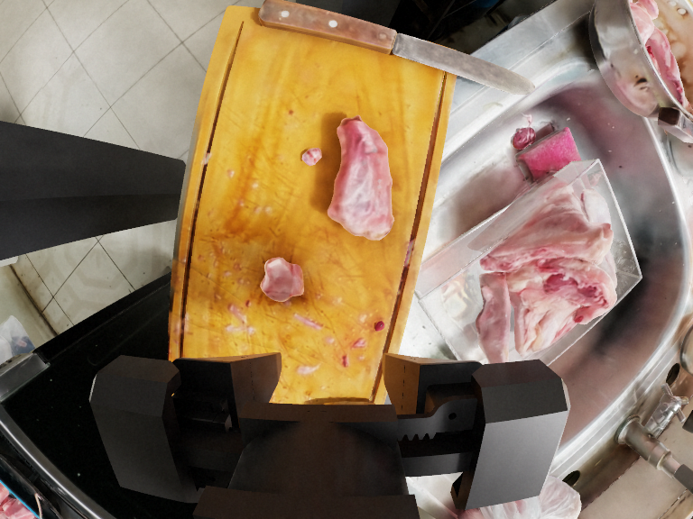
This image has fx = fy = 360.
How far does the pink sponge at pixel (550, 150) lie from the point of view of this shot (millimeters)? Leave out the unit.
369

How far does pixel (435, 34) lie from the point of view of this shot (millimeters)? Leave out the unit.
1029

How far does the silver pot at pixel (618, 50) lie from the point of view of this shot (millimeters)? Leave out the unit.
206

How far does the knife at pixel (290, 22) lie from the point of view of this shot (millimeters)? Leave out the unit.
210

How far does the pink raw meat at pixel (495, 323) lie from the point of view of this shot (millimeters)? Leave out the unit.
399

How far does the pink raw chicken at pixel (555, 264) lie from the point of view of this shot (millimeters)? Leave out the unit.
314

